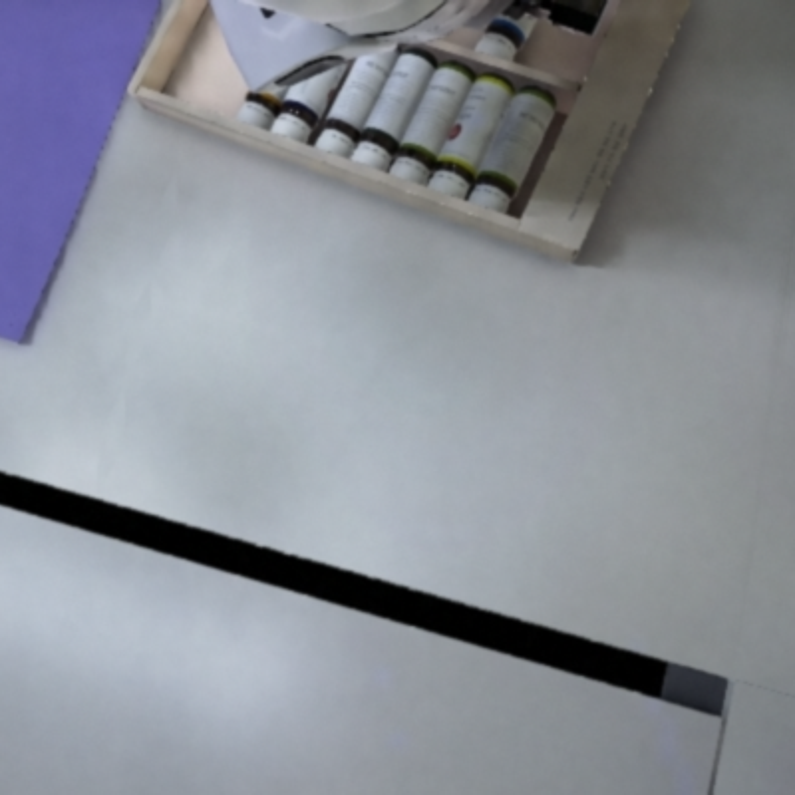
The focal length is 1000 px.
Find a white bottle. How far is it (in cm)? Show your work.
Pixel: (537, 104)
Edge pixels: (496, 186), (541, 87)
Apparent size = sqrt((541 - 496)^2 + (186 - 87)^2) = 109 px
Real size: about 6.3 cm
Distance = focal length * real size / apparent size = 1000 * 6.3 / 109 = 57.8 cm
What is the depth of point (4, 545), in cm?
58.1
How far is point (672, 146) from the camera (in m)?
0.56
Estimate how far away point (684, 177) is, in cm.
55.5
